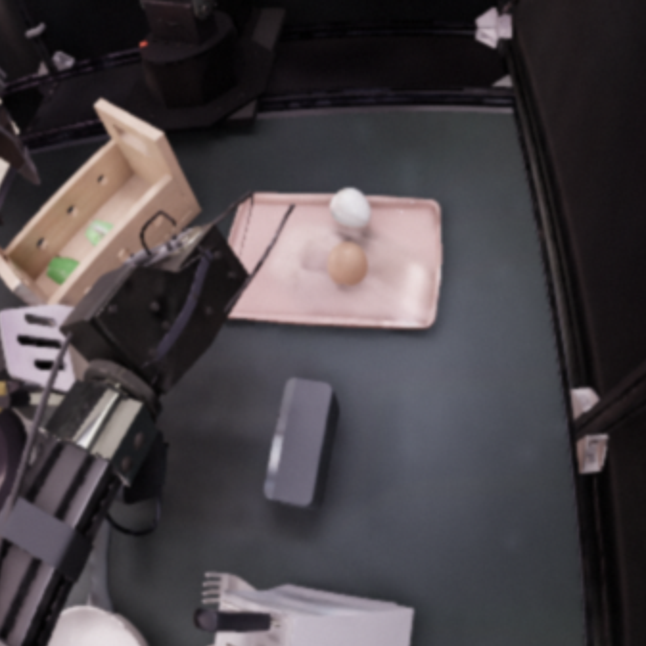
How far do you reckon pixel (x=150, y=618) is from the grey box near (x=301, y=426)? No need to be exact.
0.24m
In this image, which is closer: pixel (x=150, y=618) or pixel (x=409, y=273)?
Pixel (x=150, y=618)
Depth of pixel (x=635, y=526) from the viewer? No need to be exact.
0.31m
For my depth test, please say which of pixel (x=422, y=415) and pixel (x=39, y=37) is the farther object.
Pixel (x=39, y=37)
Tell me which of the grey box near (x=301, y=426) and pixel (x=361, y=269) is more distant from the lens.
Pixel (x=361, y=269)
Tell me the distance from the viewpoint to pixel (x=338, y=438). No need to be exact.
0.45m
